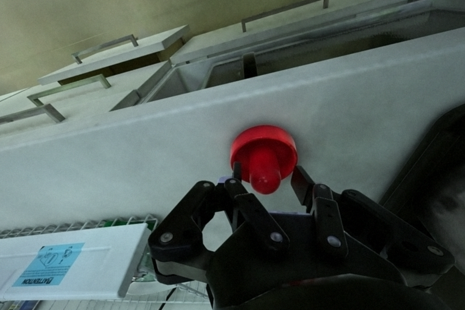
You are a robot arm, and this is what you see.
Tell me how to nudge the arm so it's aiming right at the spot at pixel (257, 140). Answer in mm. Adjust 7 mm to the left and 23 mm up.
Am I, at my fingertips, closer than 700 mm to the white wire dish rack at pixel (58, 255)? Yes.
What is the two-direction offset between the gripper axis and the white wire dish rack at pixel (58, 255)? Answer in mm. To line the gripper up with the white wire dish rack at pixel (58, 255) in its own frame, it should move 320 mm to the left and 169 mm down.
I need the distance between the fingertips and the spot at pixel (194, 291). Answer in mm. About 360 mm from the spot at pixel (194, 291).
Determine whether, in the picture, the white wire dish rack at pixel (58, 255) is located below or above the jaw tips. In the picture, the white wire dish rack at pixel (58, 255) is below the jaw tips.
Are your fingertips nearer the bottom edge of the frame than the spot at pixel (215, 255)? No.
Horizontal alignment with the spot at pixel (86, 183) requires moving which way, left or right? Hmm, left.
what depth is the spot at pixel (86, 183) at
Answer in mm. 260 mm.
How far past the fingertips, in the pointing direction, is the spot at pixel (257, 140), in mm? I'd say 25 mm.
